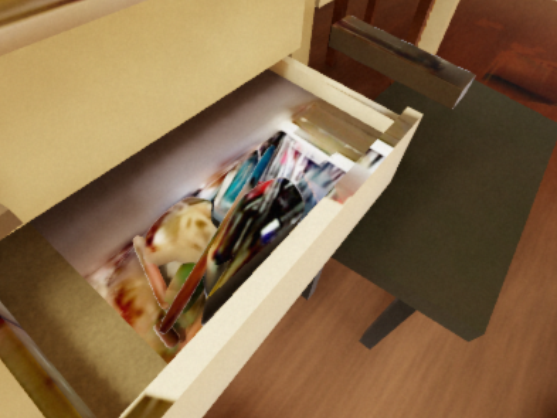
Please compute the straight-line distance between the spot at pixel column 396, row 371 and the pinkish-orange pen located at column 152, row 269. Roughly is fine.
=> 68 cm
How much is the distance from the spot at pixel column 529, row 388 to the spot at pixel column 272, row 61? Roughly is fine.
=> 88 cm
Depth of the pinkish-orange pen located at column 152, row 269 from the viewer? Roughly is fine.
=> 26 cm
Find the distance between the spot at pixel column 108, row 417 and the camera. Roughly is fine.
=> 22 cm
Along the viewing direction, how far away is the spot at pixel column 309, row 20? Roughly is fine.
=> 39 cm
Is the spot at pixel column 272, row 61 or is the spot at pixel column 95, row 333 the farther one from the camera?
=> The spot at pixel column 272, row 61
